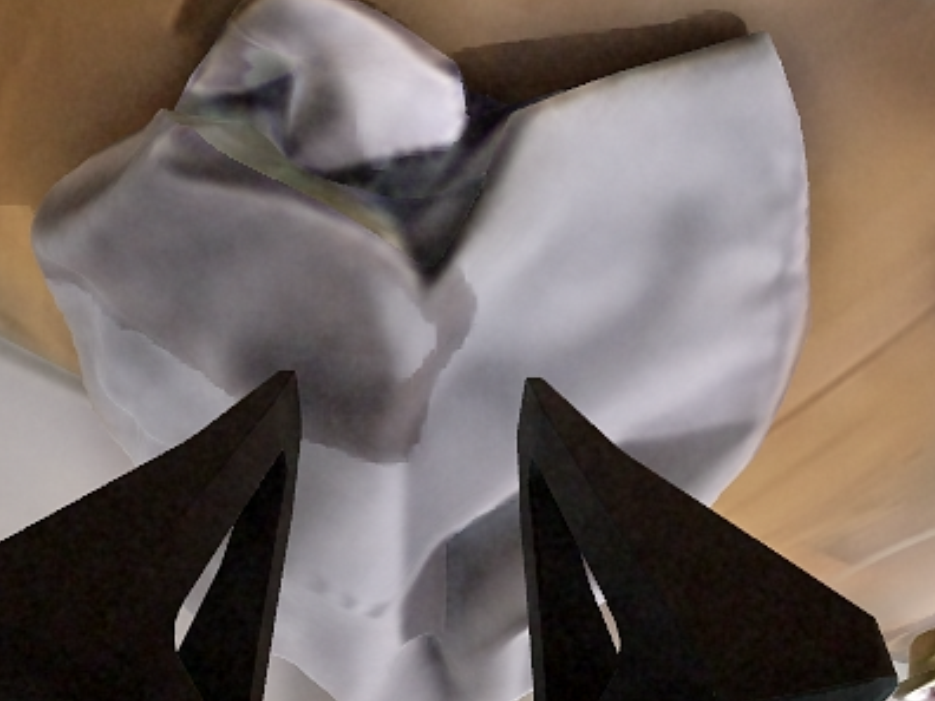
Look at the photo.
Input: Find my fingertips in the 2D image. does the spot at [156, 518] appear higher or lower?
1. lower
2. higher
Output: 1. lower
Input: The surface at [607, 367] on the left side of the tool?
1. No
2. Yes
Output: 1. No
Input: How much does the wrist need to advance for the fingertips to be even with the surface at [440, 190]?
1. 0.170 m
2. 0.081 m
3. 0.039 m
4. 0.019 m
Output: 3. 0.039 m
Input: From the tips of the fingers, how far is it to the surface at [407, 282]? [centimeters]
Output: 2.1 cm
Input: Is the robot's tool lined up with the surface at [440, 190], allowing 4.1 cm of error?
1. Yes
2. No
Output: 1. Yes
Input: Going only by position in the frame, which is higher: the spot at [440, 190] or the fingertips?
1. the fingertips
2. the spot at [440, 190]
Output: 2. the spot at [440, 190]
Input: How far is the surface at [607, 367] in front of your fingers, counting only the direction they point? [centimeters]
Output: 2.1 cm
